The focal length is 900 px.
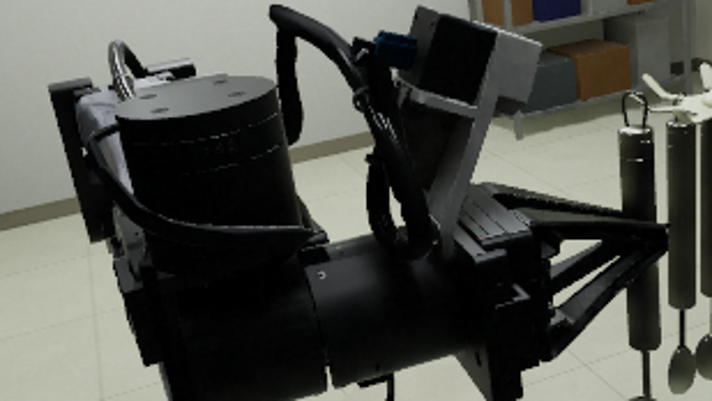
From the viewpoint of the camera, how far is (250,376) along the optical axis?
0.335 metres

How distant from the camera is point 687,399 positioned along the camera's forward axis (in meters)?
2.114

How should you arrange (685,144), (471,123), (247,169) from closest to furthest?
(247,169) < (471,123) < (685,144)

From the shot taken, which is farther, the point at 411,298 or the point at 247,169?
the point at 411,298

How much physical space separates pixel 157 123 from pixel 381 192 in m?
0.091

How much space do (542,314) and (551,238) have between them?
0.101ft

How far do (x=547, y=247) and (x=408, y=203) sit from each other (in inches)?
2.77

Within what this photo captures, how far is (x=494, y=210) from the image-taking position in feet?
1.172

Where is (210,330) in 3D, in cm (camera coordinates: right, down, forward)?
(-5.2, 4.7, 33.3)

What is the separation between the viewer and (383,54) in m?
0.326

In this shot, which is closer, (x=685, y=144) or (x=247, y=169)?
(x=247, y=169)

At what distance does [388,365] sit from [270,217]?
0.077 m

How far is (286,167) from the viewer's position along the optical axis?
0.331 meters

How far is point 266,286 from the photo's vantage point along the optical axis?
343 mm

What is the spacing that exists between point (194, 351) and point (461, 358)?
10.9 centimetres

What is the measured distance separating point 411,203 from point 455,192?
25 mm

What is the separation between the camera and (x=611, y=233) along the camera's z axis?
0.372 meters

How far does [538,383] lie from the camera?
7.534ft

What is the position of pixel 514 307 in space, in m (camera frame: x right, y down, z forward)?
(0.058, 0.040, 0.326)

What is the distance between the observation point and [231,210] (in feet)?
1.034

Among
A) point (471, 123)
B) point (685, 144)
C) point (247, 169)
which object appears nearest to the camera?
point (247, 169)

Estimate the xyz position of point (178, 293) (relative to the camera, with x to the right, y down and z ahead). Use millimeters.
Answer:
(-65, 35, 343)
